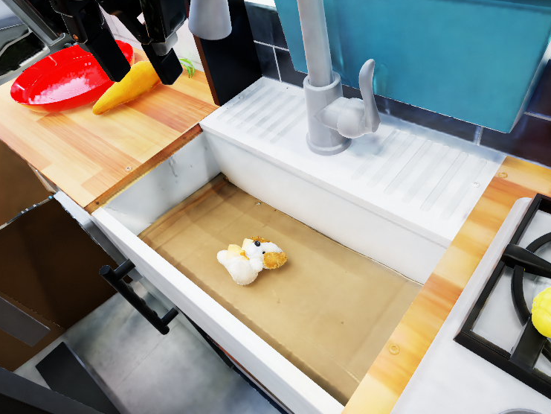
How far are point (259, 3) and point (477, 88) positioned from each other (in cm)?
27.1

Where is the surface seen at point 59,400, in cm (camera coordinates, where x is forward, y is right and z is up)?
(62.5, -32.8, -29.4)

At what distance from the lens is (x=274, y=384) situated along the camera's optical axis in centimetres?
34.0

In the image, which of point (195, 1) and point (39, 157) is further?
point (39, 157)

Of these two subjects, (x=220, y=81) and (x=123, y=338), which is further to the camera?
(x=123, y=338)

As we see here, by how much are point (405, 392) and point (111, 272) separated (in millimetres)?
440

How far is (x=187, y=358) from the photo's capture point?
0.888m

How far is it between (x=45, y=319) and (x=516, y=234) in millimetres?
995

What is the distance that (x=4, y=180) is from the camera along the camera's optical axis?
107.8cm

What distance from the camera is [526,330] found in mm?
211

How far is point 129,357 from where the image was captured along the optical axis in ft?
3.025

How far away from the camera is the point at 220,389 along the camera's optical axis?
0.827 meters

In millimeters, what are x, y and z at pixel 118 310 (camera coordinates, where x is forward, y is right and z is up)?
(1014, -393, -261)

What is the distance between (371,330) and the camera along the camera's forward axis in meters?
0.356

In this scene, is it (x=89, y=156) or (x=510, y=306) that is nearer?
(x=510, y=306)

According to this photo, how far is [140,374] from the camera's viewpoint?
2.919 feet

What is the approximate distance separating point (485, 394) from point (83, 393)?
873 millimetres

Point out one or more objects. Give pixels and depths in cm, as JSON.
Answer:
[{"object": "grey faucet", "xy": [208, 3], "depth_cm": 31.4}, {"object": "small plush dog", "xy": [239, 263], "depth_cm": 39.2}]
